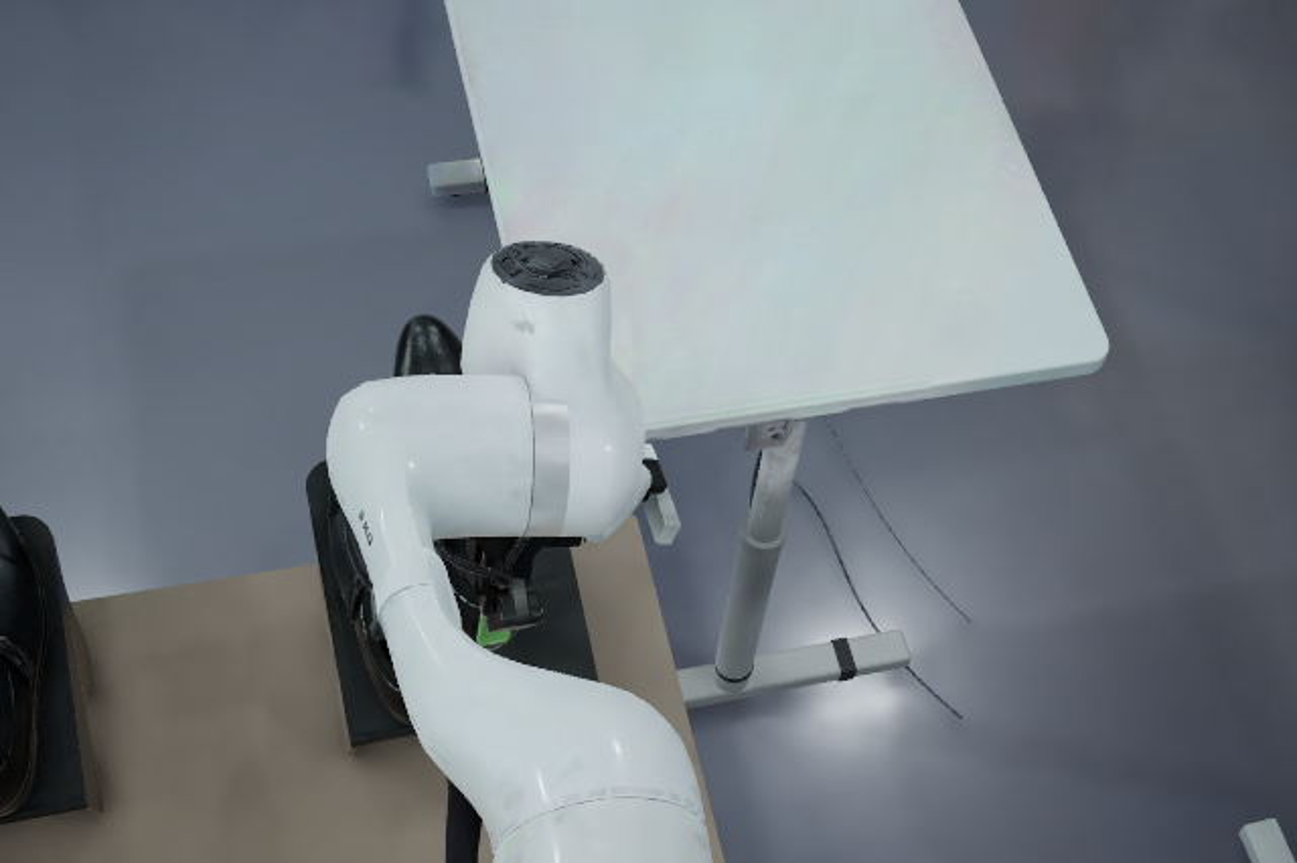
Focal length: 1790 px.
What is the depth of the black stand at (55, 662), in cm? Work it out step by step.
Actual size ≈ 21.6 cm
Endpoints: (51, 814), (58, 555)
Size in pixels = √((58 - 51)² + (814 - 555)²) = 259 px
Distance = focal length · actual size / size in pixels = 1790 · 21.6 / 259 = 149.3 cm
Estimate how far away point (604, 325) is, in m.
1.074
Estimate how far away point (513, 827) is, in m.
0.884
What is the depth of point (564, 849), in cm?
85.9
